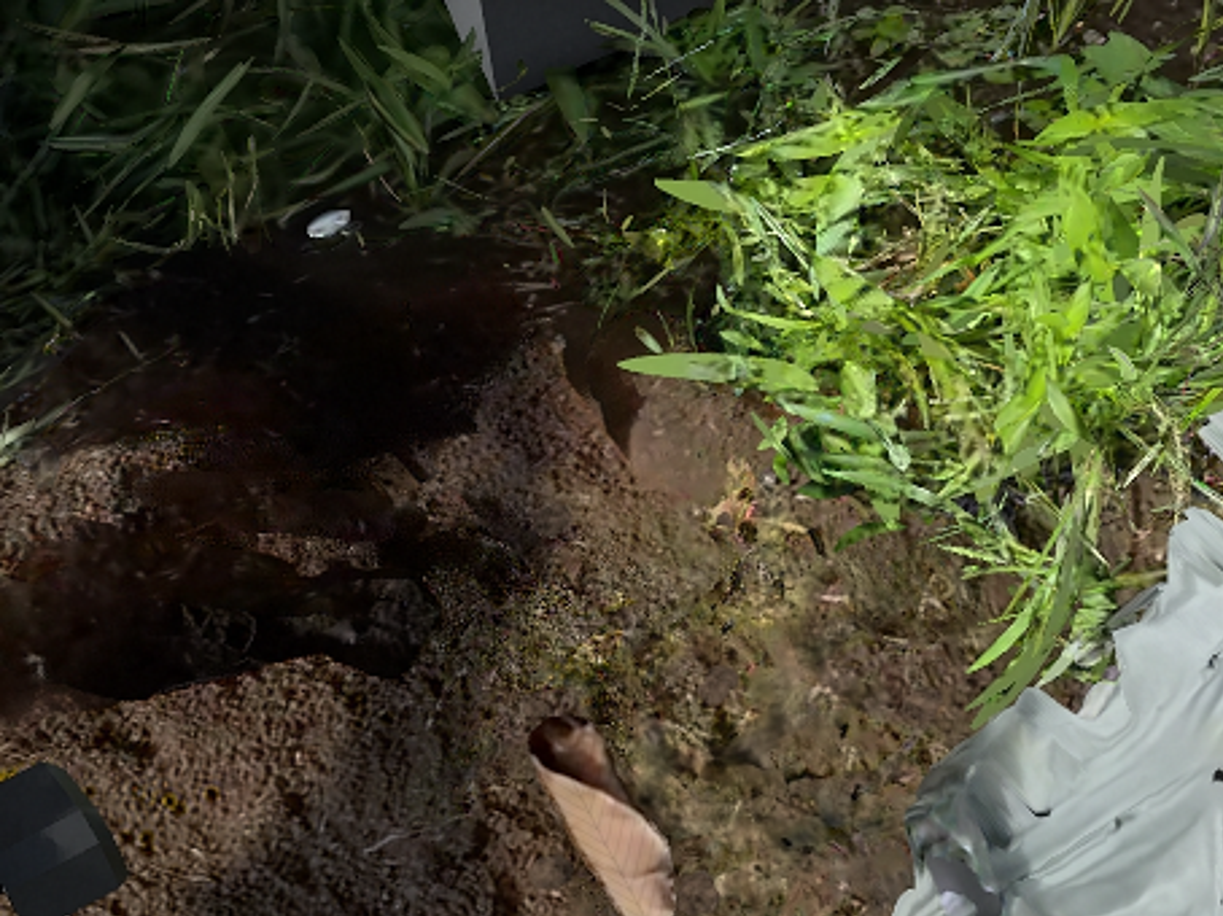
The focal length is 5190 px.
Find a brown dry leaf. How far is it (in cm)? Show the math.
Position in the image: (577, 758)
Edge pixels: (573, 843), (637, 804)
Span in pixels = √((637 − 573)² + (843 − 804)²) = 75 px
Real span ≈ 2.7 cm
Distance from the camera = focal length × real span ÷ span in pixels = 5190 × 2.7 ÷ 75 = 186.8 cm
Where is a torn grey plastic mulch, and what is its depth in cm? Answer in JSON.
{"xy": [1016, 839], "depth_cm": 180.9}
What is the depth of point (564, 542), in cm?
191.5
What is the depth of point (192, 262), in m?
2.083
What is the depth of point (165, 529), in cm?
193.6
